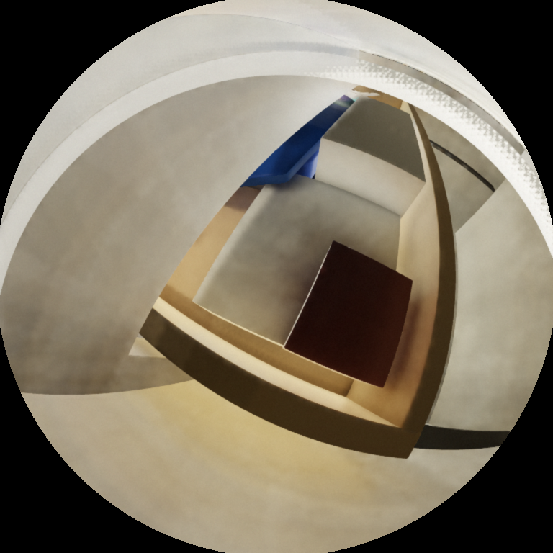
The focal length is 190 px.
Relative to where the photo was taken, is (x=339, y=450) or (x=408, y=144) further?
(x=408, y=144)

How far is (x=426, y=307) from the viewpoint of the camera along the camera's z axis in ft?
0.267

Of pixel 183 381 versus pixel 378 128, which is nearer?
pixel 183 381

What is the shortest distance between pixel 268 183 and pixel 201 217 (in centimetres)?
10.6

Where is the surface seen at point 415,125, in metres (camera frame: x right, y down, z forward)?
(0.211, -0.229, 0.174)

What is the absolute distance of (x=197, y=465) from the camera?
4.0 cm

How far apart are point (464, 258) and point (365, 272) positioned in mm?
803

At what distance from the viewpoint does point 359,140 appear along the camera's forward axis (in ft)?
0.403

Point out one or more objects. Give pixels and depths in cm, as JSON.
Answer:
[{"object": "maroon box", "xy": [353, 322], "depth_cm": 8.8}]

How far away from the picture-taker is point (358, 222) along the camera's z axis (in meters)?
0.143

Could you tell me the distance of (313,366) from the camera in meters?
0.139

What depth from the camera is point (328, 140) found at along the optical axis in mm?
121

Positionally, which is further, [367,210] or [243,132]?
[367,210]

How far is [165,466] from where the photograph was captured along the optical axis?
31mm

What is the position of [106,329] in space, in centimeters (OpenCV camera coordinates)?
(-5.4, 1.7, 4.3)

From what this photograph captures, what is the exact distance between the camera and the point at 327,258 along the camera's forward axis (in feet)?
0.329

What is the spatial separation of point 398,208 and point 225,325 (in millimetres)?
182

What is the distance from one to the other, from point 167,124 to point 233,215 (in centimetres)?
16.9
